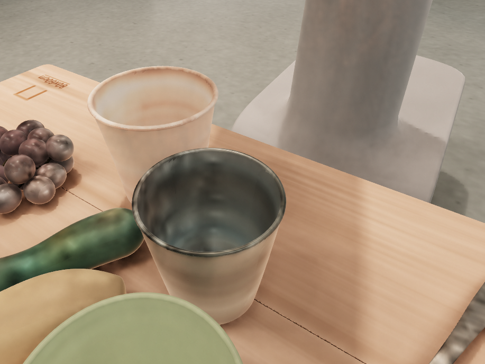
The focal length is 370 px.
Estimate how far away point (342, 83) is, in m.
0.528
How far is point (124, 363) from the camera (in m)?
0.165
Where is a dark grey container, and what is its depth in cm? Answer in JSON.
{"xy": [208, 265], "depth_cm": 16.7}
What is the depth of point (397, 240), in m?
0.267
